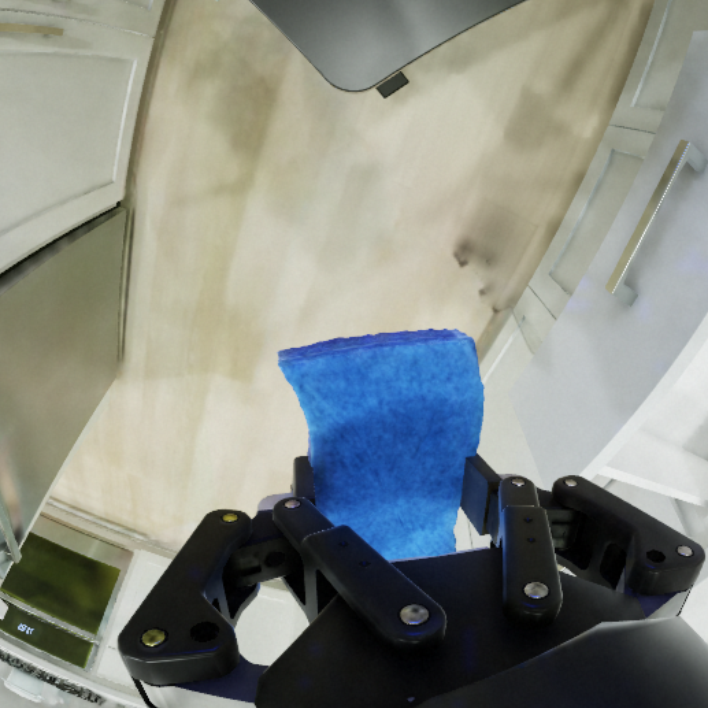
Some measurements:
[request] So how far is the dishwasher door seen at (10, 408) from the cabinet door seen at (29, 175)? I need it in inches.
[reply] Estimated: 17.3 inches.
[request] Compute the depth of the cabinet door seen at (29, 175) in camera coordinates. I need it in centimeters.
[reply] The cabinet door seen at (29, 175) sits about 50.1 centimeters away.
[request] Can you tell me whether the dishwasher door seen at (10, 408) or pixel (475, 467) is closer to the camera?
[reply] Pixel (475, 467) is nearer.
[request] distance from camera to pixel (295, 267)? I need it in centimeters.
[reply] I'd estimate 111.6 centimeters.
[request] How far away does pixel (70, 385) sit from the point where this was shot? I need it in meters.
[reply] Roughly 0.868 meters.
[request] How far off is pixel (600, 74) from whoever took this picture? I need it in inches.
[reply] That's 30.9 inches.
